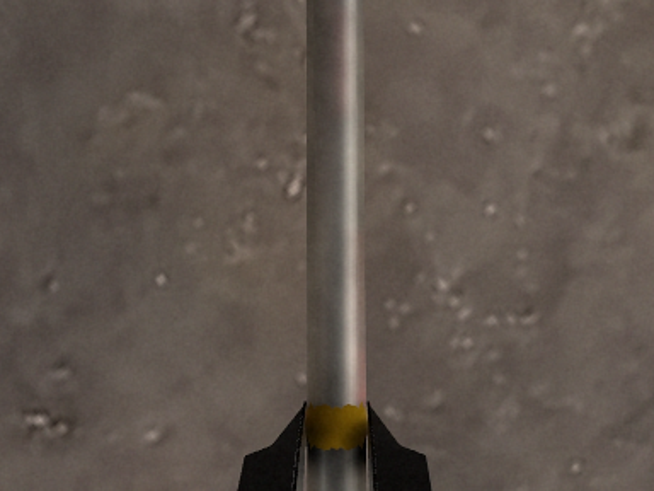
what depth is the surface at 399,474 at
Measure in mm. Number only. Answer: 156
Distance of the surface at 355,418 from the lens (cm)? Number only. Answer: 18.2
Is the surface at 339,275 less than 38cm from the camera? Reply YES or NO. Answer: YES
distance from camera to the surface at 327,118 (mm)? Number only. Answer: 185
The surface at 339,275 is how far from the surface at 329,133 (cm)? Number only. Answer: 3.4
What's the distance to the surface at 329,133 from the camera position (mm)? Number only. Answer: 185
